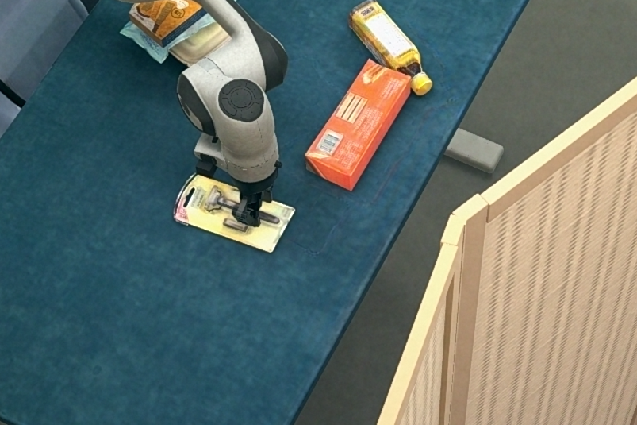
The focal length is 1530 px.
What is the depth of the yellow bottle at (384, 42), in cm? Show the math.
Real span ≈ 6.8 cm
Opposite edges: (371, 53), (399, 30)
Span in pixels = √((399 - 371)² + (53 - 30)²) = 36 px
Distance from the camera = focal length · real span / span in pixels = 1530 · 6.8 / 36 = 289.0 cm
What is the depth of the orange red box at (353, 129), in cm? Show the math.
Real span ≈ 23.3 cm
Opposite edges: (324, 178), (390, 69)
Span in pixels = √((390 - 324)² + (178 - 69)²) = 127 px
Distance from the camera = focal length · real span / span in pixels = 1530 · 23.3 / 127 = 280.7 cm
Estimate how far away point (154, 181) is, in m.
2.650
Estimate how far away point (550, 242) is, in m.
1.717
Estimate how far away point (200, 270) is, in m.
2.560
